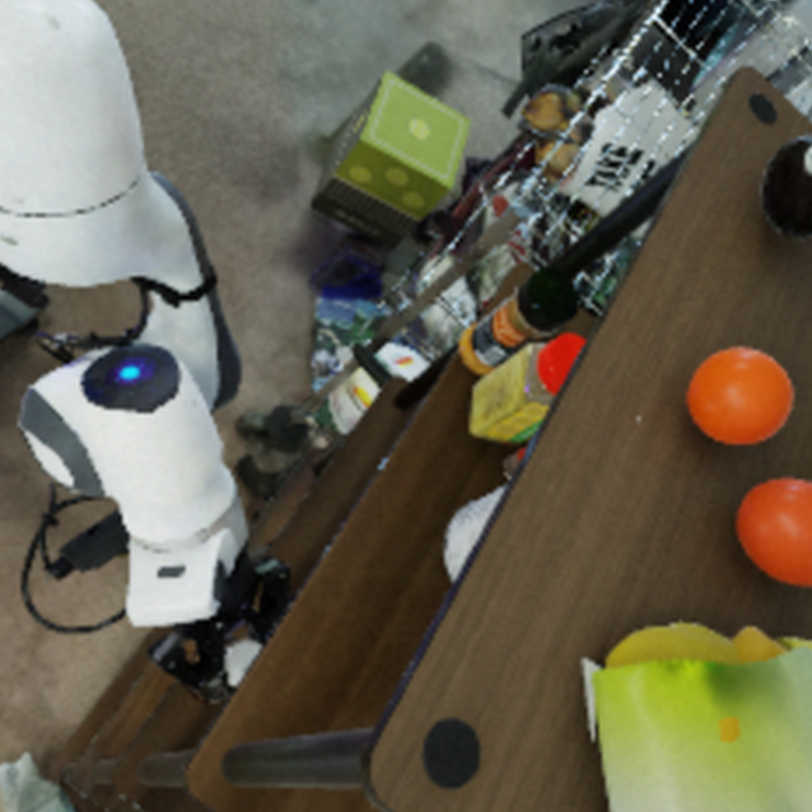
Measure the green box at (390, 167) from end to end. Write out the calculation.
Physical size: about 35.7 cm
Opposite edges: (355, 230), (431, 98)
Size in the image = sqrt((431 - 355)^2 + (230 - 98)^2) = 152 px
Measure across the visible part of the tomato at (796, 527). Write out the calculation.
Physical size: about 5.7 cm
Opposite edges: (796, 479), (796, 583)
Size in the image = 583 - 479 = 104 px
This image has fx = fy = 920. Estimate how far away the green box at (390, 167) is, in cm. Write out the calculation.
Depth = focal length * physical size / size in the image = 920 * 35.7 / 152 = 216.1 cm
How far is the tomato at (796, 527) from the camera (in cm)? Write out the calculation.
Depth = focal length * physical size / size in the image = 920 * 5.7 / 104 = 50.4 cm
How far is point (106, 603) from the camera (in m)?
1.64
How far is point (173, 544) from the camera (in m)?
0.70
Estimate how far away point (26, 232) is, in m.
0.54
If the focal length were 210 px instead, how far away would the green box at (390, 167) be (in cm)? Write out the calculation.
Depth = focal length * physical size / size in the image = 210 * 35.7 / 152 = 49.3 cm
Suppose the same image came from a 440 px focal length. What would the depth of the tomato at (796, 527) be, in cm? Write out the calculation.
Depth = focal length * physical size / size in the image = 440 * 5.7 / 104 = 24.1 cm
